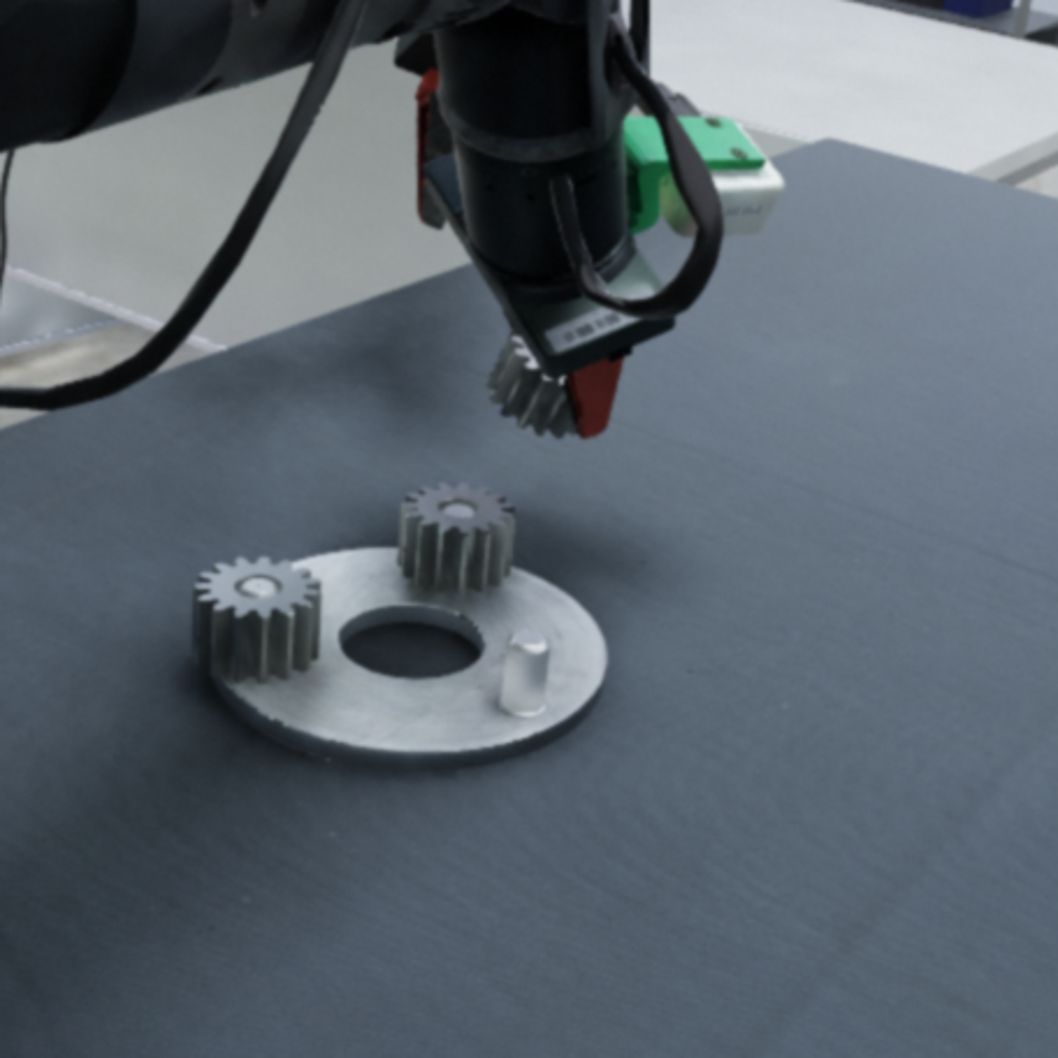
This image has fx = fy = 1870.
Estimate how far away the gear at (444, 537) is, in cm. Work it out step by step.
Real span ~ 4.2 cm
Opposite edges: (399, 534), (512, 542)
Apparent span = sqrt((512 - 399)**2 + (542 - 534)**2) = 113 px
Depth = focal length * real span / apparent span = 1870 * 4.2 / 113 = 69.5 cm
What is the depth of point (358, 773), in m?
0.592
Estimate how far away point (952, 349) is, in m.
1.013
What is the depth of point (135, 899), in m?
0.525
